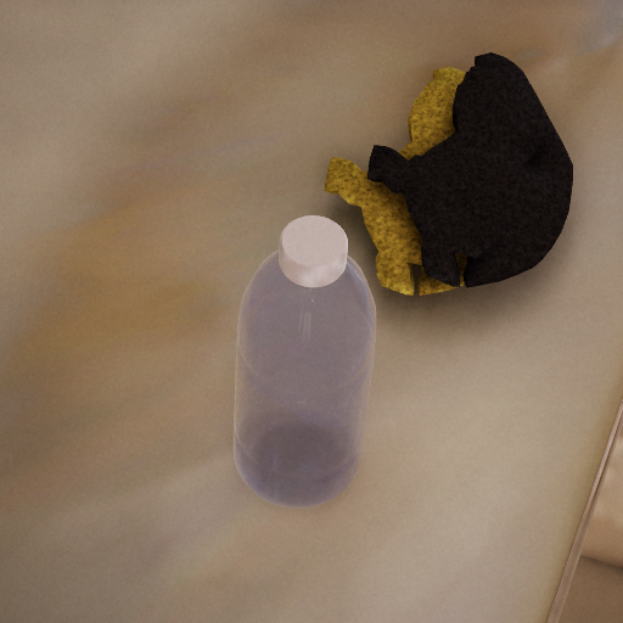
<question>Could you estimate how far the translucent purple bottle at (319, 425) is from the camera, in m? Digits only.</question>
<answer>1.07</answer>
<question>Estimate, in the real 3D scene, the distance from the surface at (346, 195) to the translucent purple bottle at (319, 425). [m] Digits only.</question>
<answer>0.19</answer>
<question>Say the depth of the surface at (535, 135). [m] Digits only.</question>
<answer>1.24</answer>
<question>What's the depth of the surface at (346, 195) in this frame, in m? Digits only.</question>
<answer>1.23</answer>
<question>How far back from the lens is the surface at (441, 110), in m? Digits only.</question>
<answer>1.25</answer>
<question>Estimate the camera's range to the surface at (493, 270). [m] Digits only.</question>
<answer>1.20</answer>
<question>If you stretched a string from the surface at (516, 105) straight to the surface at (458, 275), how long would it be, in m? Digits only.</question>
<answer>0.11</answer>
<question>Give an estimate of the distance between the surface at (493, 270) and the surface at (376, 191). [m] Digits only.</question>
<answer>0.08</answer>
